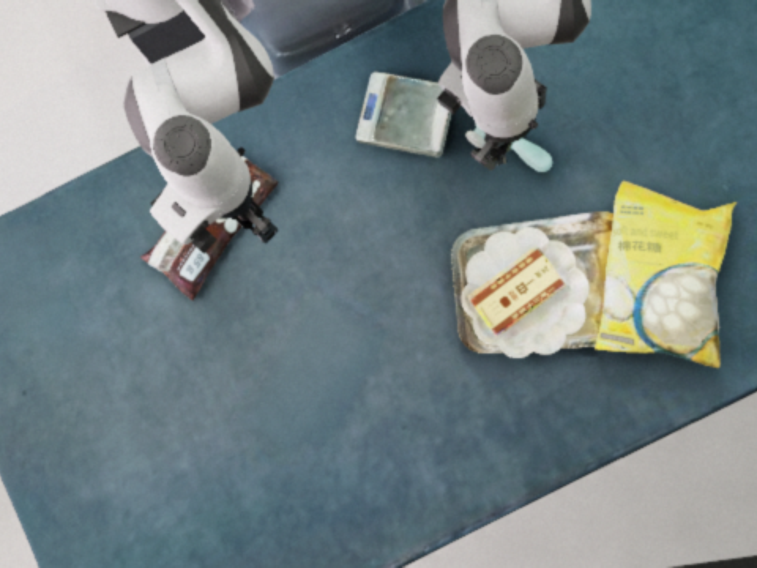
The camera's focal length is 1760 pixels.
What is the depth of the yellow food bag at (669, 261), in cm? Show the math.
True span ≈ 21.4 cm
Edges: (657, 353), (678, 202)
Span in the image = √((678 − 657)² + (353 − 202)²) = 152 px
Distance = focal length × true span ÷ span in the image = 1760 × 21.4 ÷ 152 = 247.8 cm
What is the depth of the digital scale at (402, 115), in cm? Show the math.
True span ≈ 12.9 cm
Edges: (362, 106), (449, 122)
Span in the image = √((449 − 362)² + (122 − 106)²) = 88 px
Distance = focal length × true span ÷ span in the image = 1760 × 12.9 ÷ 88 = 258.0 cm
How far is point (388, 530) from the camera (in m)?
2.411
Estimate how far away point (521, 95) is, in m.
2.149
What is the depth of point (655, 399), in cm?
240.2
